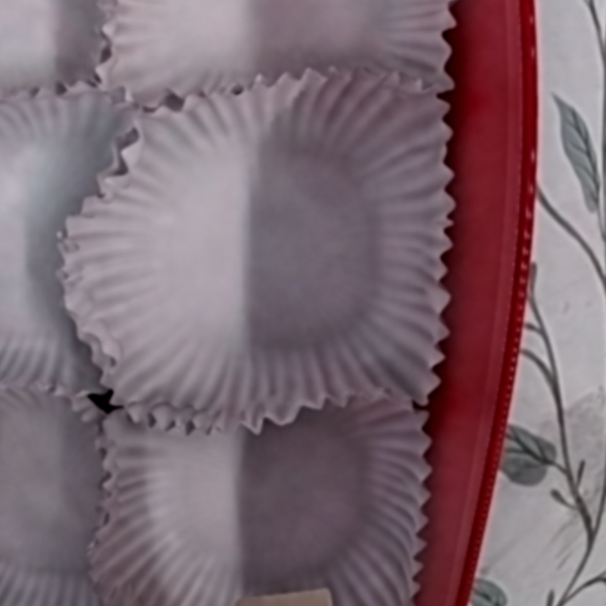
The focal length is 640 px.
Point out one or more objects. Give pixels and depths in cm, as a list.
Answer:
- paper cup (276,487): 15.2 cm

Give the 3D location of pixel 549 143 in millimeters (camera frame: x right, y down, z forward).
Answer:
(59, -39, 142)

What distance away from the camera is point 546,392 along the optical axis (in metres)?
0.154

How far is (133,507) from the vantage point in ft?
0.455

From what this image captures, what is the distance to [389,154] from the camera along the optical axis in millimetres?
131

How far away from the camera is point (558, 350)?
15.2 centimetres

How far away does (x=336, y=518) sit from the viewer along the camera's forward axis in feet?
0.501

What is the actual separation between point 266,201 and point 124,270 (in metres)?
0.034

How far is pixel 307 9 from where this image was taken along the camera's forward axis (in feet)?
0.430

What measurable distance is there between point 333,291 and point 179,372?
0.127 feet

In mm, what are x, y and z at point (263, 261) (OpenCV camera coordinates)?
(-9, -9, 141)

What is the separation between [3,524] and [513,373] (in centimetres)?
13.3

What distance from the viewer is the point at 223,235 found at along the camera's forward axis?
139 mm

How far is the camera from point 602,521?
163mm

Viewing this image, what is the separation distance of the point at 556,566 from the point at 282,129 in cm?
14.1
